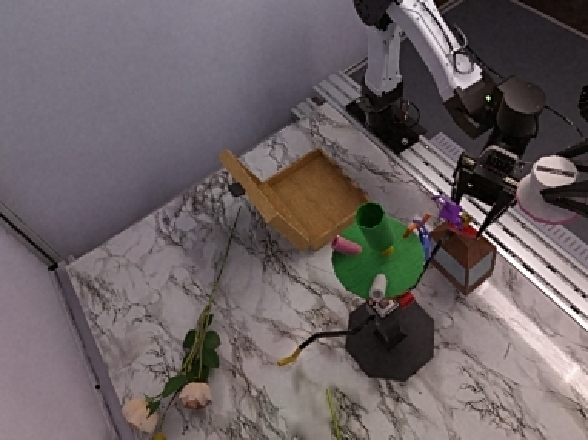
Of the pale roses at (194, 393) and the wooden box at (319, 210), the one sitting further away is the wooden box.
The distance separating the purple bent connector at (453, 208) and the wooden box at (319, 210) is roughly 45.9cm.
Taking depth into account, the white flared cylinder at (528, 188) and the pedestal at (396, 363) are 47.1cm apart.
